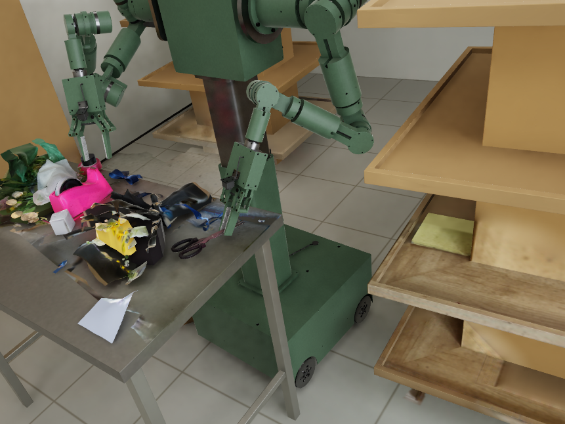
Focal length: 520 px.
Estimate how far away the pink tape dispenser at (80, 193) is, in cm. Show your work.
Actual size ~ 19.0 cm
Opposite edges: (54, 211), (104, 177)
Apparent size = sqrt((104 - 54)**2 + (211 - 177)**2) = 60 px
Depth = focal length * actual size / apparent size = 520 * 19.0 / 60 = 164.7 cm
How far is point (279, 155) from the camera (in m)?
3.116
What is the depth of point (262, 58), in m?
1.478
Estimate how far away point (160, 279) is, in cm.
129.4
